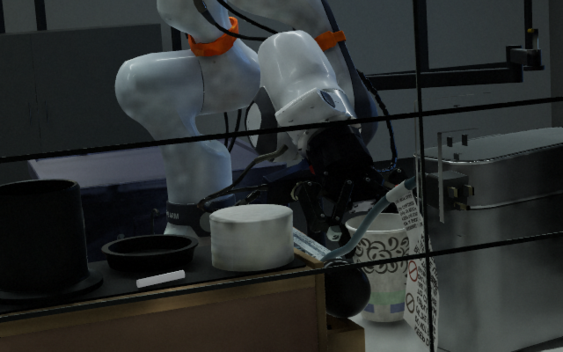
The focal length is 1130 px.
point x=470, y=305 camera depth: 1188 mm
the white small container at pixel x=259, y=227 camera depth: 826 mm
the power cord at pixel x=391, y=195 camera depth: 946 mm
